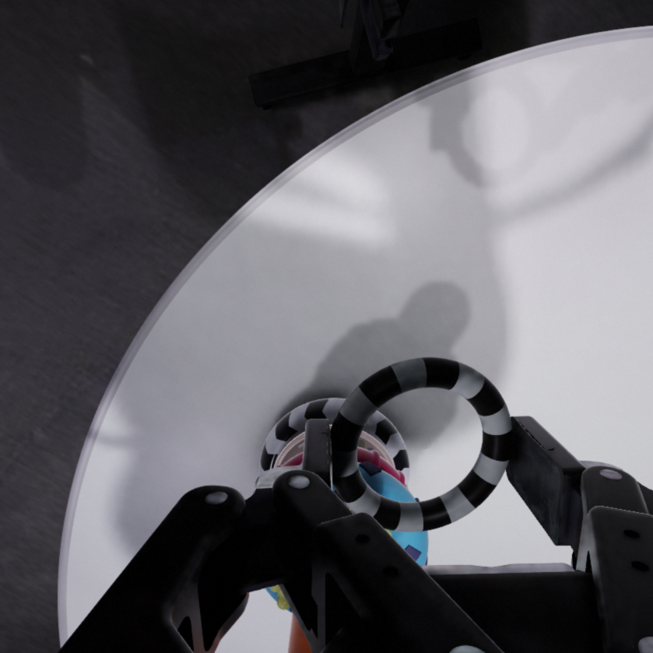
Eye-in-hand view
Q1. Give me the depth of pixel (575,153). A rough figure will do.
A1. Approx. 33 centimetres

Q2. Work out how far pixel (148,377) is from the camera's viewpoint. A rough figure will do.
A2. Approx. 36 centimetres

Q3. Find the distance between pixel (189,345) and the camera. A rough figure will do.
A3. Approx. 35 centimetres

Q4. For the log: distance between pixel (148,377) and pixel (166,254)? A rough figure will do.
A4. Approx. 111 centimetres

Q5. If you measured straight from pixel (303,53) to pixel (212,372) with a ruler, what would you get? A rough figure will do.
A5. Approx. 120 centimetres

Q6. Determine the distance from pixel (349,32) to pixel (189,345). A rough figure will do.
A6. Approx. 123 centimetres

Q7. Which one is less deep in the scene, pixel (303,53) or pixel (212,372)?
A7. Pixel (212,372)

